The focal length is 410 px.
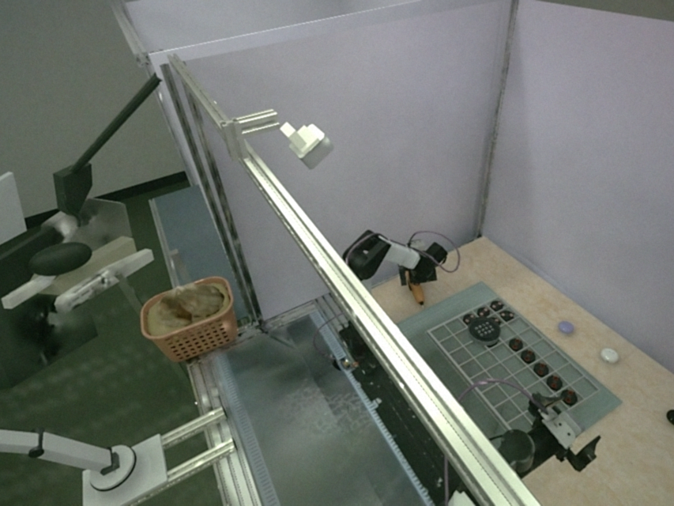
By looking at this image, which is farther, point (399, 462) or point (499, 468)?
point (399, 462)

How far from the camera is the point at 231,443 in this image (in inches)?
46.83

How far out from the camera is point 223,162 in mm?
1158

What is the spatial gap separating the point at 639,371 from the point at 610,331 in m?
0.16

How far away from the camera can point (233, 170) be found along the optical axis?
3.883 ft

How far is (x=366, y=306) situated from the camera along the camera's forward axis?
0.31m

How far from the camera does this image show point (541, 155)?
139.8 cm

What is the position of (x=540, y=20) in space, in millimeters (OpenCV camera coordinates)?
(632, -724, 1230)

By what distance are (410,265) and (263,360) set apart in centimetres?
60.7

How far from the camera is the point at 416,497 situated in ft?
3.41

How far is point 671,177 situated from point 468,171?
70.4cm

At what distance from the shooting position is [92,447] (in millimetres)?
1051

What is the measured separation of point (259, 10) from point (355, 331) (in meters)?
1.74

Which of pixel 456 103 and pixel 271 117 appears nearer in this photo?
pixel 271 117

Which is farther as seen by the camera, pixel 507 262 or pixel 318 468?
pixel 507 262

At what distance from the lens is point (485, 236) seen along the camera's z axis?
1847 millimetres

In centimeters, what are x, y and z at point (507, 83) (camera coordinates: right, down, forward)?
(61.5, -61.0, 143.1)
